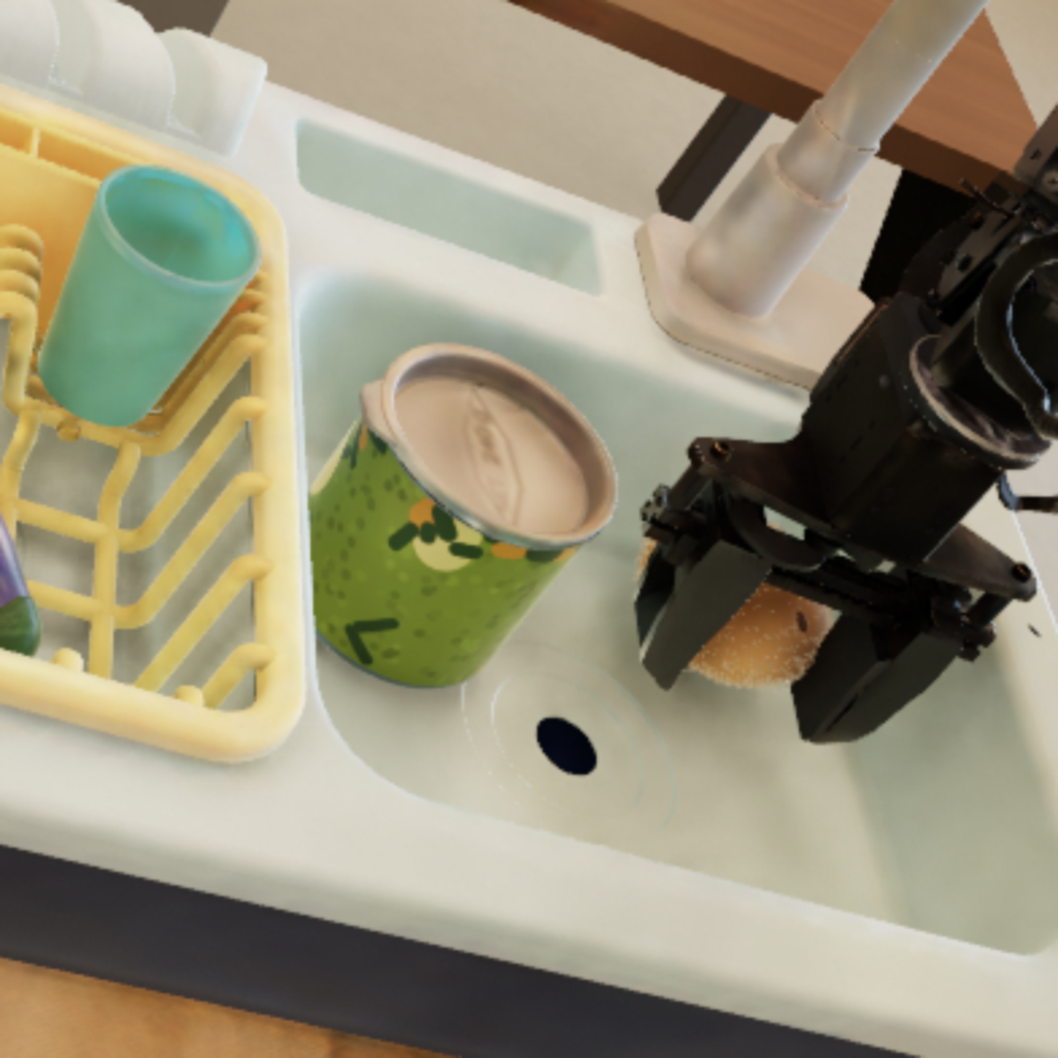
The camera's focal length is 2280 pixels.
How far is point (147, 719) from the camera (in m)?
0.431
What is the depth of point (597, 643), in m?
0.619
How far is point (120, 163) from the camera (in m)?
0.553
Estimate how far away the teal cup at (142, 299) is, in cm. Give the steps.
Physical size ≈ 6.2 cm
Edge pixels: (83, 418), (202, 181)
Size in the image = √((202 - 83)² + (418 - 181)²) = 265 px
Depth = focal length × physical size / size in the image = 2280 × 6.2 / 265 = 53.3 cm
